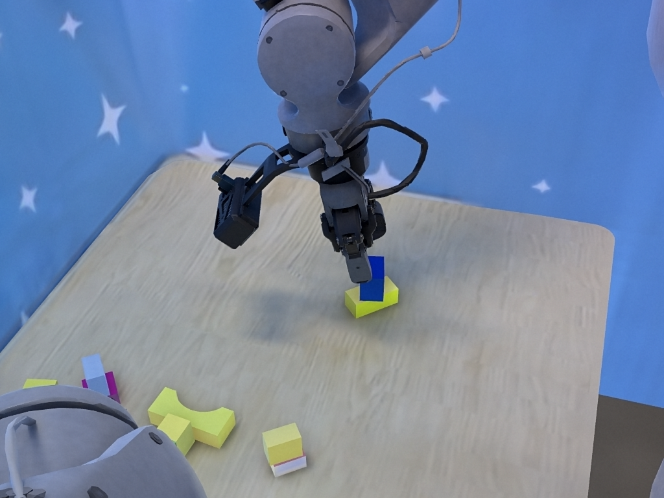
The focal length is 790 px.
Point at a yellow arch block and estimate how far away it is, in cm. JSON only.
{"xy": [213, 430], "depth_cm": 71.2}
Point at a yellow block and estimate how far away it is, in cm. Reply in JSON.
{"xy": [276, 449], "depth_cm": 67.5}
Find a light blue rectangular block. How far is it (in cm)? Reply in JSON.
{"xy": [95, 380], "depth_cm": 73.2}
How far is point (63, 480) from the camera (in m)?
0.191
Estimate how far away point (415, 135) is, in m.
0.645
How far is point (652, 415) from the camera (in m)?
1.658
